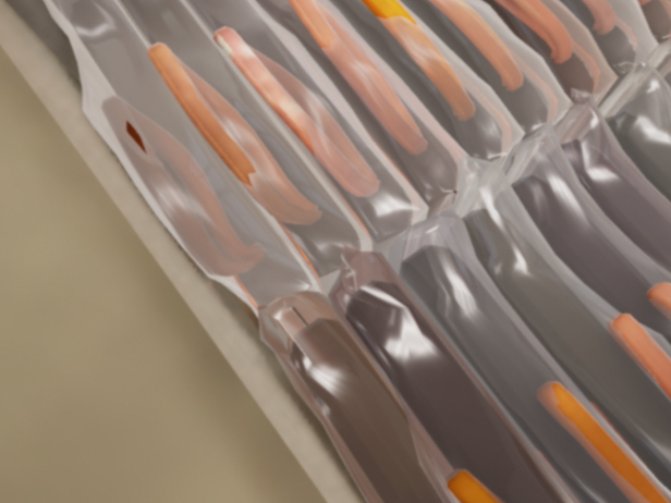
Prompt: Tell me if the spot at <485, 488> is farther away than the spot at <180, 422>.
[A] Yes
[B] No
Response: A

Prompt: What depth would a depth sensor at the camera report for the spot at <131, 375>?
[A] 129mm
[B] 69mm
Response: B

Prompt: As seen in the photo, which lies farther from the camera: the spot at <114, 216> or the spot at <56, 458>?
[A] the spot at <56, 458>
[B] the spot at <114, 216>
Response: B

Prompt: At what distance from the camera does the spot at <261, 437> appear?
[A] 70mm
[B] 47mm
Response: A

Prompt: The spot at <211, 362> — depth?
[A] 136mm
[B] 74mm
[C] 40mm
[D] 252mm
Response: B

